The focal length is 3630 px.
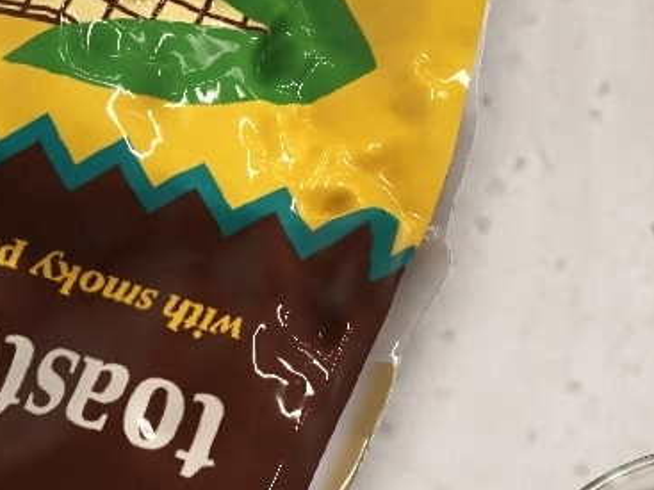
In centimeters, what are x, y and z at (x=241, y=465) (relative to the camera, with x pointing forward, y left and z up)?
(50.8, 1.2, -3.1)

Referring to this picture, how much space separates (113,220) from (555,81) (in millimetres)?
73

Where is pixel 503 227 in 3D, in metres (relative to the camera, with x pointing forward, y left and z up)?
(0.539, -0.026, 0.003)

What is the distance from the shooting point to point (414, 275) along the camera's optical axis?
1.693ft

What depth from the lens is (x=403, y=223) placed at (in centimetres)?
50.8

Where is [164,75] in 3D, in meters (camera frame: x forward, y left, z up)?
(0.517, 0.023, 0.024)

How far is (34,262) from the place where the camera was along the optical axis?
52.2cm

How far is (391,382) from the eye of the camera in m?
0.515

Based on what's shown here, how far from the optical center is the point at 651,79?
0.543 metres

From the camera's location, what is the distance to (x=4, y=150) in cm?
51.6

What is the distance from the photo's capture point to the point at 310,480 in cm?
51.2

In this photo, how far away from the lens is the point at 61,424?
1.683ft

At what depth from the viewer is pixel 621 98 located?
0.542 m
